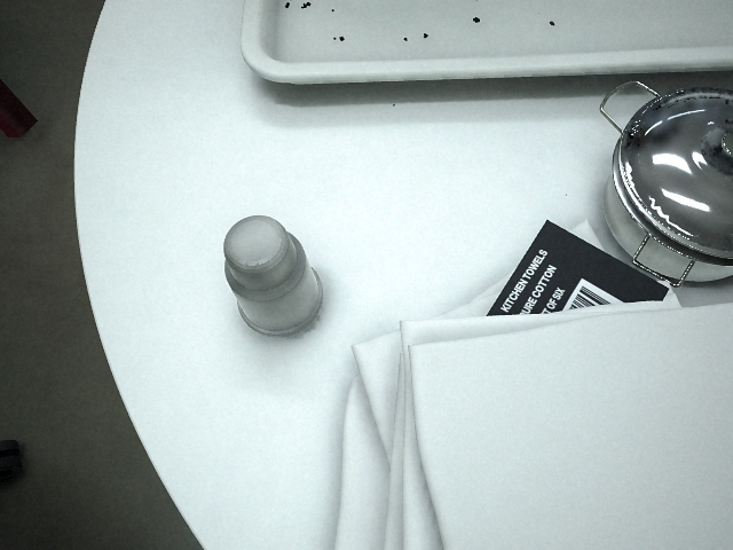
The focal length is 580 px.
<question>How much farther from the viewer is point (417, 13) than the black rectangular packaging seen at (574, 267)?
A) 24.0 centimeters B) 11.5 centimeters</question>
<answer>B)</answer>
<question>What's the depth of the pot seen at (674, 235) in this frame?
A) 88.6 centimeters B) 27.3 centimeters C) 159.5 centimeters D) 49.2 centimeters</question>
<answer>B)</answer>
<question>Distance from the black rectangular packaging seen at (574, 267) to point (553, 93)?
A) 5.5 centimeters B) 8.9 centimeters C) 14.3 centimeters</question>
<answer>C)</answer>
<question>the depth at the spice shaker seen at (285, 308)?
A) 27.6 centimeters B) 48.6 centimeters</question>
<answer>A)</answer>
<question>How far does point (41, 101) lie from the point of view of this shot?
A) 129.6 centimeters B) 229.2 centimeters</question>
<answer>A)</answer>
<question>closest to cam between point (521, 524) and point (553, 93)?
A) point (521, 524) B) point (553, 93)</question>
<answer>A)</answer>
